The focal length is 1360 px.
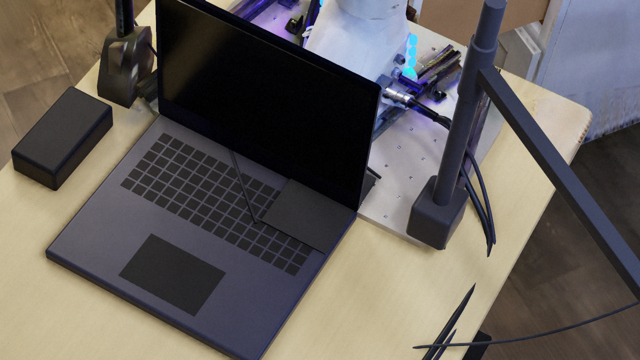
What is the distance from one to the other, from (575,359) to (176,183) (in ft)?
3.60

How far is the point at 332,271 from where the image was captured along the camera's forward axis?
6.163 feet

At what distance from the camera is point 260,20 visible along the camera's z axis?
6.968ft

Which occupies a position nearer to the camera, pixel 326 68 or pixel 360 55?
pixel 326 68

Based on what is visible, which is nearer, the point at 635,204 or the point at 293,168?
the point at 293,168

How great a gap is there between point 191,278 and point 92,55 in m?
1.30

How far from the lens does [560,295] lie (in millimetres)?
2767

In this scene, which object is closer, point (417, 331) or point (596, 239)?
point (596, 239)

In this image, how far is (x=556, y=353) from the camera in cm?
268.9

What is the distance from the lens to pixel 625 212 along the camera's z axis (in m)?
2.90

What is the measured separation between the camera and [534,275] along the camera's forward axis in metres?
2.79

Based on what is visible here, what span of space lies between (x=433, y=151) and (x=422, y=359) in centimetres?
34.3

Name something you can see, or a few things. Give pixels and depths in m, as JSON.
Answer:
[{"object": "laptop", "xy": [272, 119], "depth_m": 1.848}, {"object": "power brick", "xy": [72, 142], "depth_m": 1.912}, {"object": "black cord", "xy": [487, 204], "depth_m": 1.943}]

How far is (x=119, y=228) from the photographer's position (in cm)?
186.6

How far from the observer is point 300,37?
2.04 meters

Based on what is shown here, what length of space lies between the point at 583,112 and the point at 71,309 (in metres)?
0.83

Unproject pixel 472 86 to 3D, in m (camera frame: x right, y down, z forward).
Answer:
(0.181, -0.111, 1.620)

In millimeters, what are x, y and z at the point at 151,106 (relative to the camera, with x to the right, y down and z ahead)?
(-248, -108, 2006)
